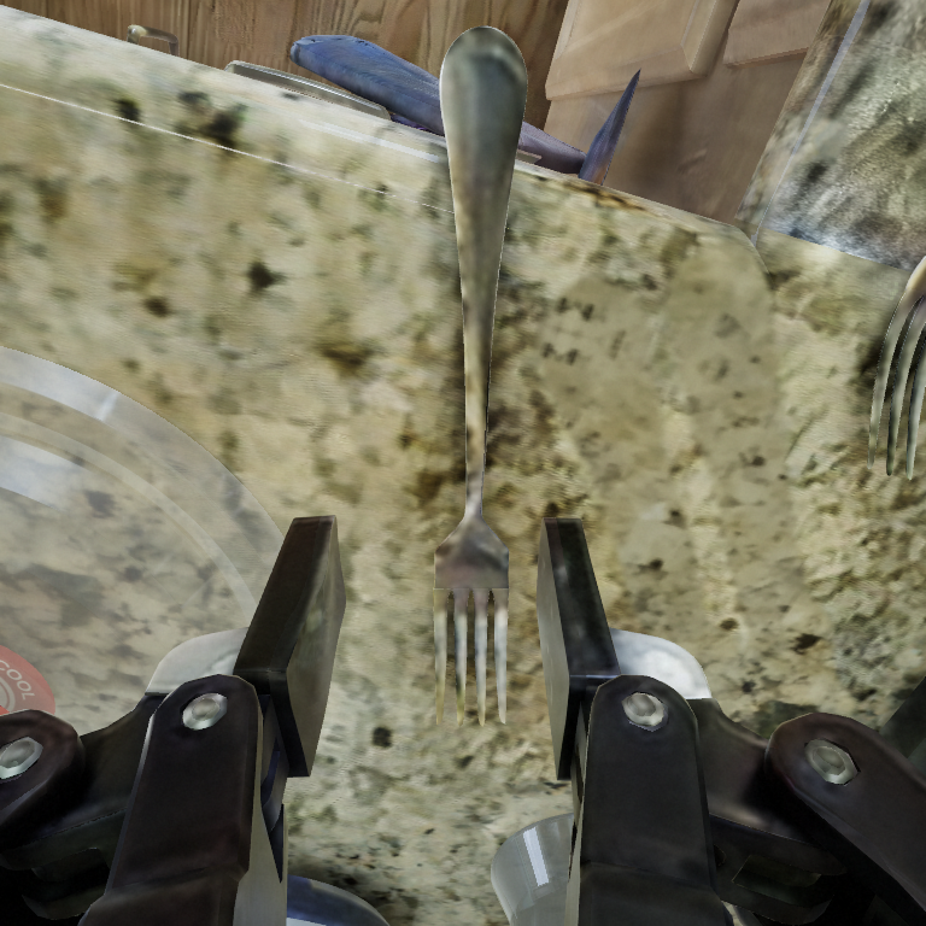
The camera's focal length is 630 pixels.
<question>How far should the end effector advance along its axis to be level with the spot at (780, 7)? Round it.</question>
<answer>Measured along the approach axis, the fingertips are short of the spot at (780, 7) by 0.21 metres.</answer>
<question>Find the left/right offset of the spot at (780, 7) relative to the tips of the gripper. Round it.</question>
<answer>The horizontal offset in the image from the tool tip to the spot at (780, 7) is 0.13 metres to the right.</answer>
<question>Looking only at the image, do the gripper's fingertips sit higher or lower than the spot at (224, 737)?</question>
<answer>The gripper's fingertips are higher in the image.</answer>
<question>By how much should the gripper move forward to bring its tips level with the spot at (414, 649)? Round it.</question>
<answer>Along the tool axis, the spot at (414, 649) sits beyond the tool tip by 0.08 metres.</answer>
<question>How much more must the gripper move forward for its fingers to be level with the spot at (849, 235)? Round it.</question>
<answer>Moving straight along its axis, the tool tip reaches the level of the spot at (849, 235) after 0.08 metres.</answer>
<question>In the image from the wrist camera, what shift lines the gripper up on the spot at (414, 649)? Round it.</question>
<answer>Relative to where the gripper currently aims, the spot at (414, 649) lies 0.01 metres to the left and 0.10 metres down.</answer>
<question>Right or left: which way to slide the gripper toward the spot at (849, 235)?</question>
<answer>Relative to the gripper, the spot at (849, 235) is on the right.</answer>
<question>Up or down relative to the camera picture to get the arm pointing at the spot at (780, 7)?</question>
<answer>In the wrist camera image, pointing straight at the spot at (780, 7) requires the gripper to move up.</answer>
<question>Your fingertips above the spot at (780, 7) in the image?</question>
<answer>No.</answer>
